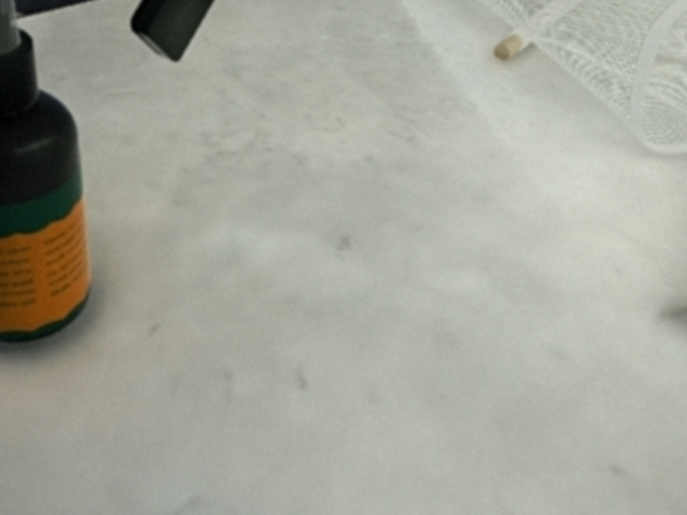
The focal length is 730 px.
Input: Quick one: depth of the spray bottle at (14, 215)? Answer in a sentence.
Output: The camera is separated from the spray bottle at (14, 215) by 213 mm.
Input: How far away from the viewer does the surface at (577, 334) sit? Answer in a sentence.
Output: In this image, the depth of the surface at (577, 334) is roughly 301 mm.
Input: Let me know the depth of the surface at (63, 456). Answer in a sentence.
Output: The surface at (63, 456) lies at roughly 229 mm from the camera.
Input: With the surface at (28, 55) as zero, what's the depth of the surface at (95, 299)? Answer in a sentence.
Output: Relative to the surface at (28, 55), the surface at (95, 299) is further back by 78 mm.
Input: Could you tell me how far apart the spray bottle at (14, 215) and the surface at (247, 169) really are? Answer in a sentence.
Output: The distance separating the spray bottle at (14, 215) and the surface at (247, 169) is roughly 147 mm.
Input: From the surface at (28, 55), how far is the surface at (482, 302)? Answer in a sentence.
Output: distance from the surface at (28, 55) to the surface at (482, 302) is roughly 196 mm
